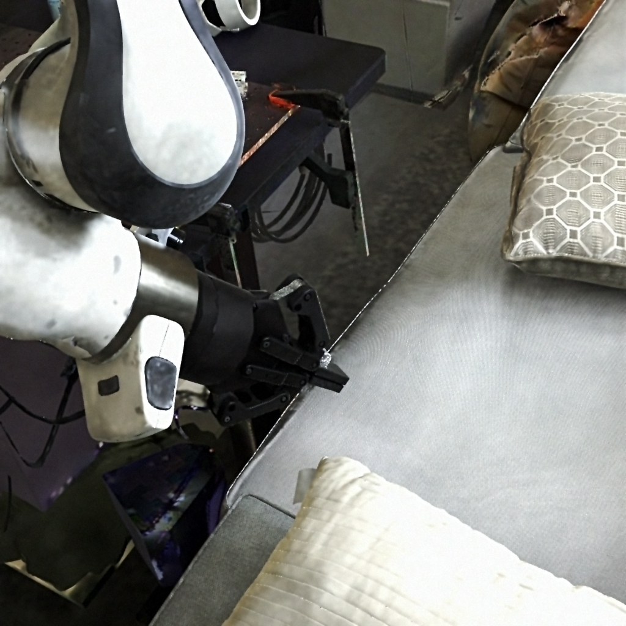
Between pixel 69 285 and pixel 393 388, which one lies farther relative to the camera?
pixel 393 388

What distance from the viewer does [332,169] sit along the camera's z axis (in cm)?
109.7

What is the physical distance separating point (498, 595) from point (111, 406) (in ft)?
1.210

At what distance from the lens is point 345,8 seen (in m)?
2.375

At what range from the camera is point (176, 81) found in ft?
1.388

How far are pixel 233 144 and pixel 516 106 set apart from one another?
1.804 metres

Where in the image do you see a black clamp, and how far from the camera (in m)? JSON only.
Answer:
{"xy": [343, 179], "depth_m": 1.084}

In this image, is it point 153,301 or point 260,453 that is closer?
point 153,301

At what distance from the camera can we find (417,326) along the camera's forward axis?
1243mm

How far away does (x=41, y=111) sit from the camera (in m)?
0.447

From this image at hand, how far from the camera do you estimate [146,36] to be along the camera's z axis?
0.418 metres

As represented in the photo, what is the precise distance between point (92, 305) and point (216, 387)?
0.146 metres

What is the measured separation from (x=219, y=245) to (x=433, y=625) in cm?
42.8

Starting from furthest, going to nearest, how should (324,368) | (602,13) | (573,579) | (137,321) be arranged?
(602,13)
(573,579)
(324,368)
(137,321)

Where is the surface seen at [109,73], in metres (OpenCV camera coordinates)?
(-0.096, -0.113, 0.412)

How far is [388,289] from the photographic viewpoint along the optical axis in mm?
1358

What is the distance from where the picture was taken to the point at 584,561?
980 millimetres

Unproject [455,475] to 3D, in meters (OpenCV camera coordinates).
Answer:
(0.172, 0.197, 1.056)
